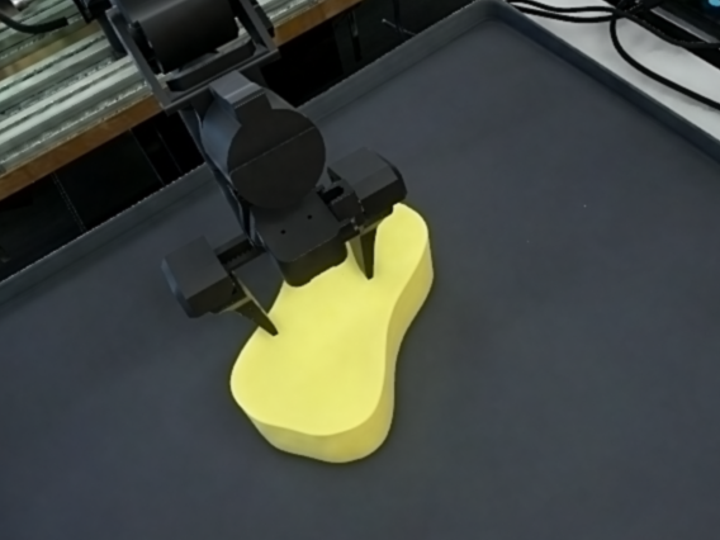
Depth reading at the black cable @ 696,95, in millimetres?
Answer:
Somewhere near 703 mm.
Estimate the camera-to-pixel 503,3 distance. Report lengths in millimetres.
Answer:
Its depth is about 809 mm.
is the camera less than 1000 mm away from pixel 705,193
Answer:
Yep.
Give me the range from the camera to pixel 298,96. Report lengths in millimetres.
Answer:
Depth: 1120 mm.
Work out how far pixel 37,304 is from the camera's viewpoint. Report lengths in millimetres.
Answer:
About 702 mm from the camera.
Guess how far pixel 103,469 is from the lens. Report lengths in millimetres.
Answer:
The camera is 589 mm from pixel 103,469.
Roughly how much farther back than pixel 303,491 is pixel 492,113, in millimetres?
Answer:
Pixel 492,113 is farther by 197 mm.
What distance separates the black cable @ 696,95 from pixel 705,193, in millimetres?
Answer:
It's about 123 mm.
